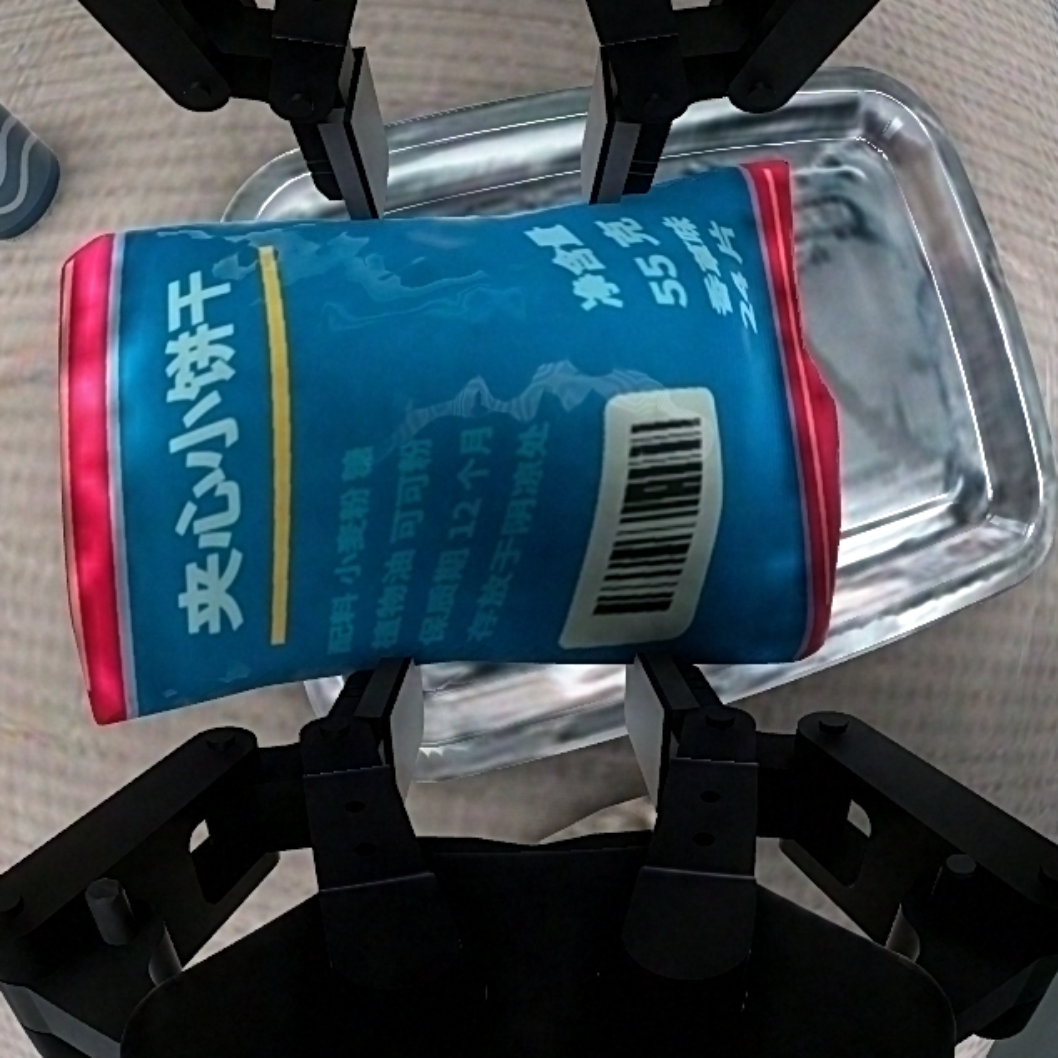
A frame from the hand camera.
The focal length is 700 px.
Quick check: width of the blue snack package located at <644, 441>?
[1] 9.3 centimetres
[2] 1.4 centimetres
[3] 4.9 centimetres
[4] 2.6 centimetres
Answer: 1
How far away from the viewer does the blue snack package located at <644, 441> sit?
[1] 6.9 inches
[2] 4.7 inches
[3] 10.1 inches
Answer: 2
